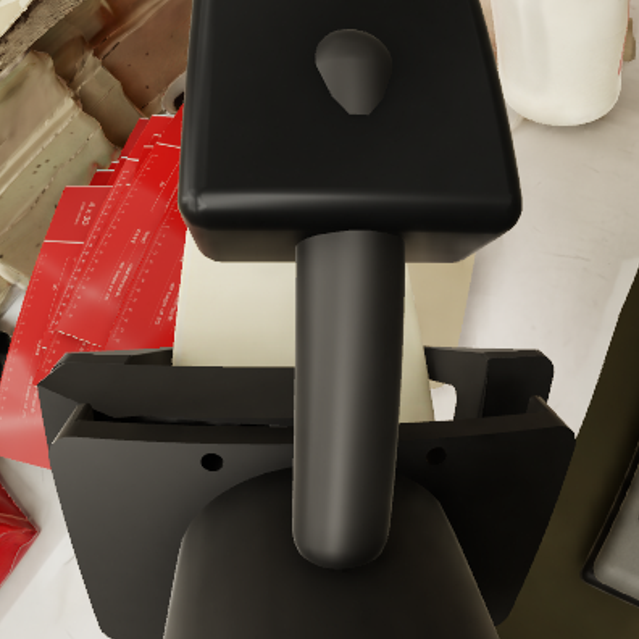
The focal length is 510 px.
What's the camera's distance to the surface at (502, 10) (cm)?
Looks like 41.3 centimetres.

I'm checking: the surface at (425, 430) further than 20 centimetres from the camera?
Nope.

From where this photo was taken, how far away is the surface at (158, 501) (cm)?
Its depth is about 8.8 centimetres.

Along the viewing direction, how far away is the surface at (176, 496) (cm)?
The camera is 8.8 centimetres from the surface at (176, 496).

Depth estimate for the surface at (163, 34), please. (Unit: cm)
It's roughly 66.5 centimetres from the lens.

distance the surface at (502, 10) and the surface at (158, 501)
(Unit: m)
0.508 metres

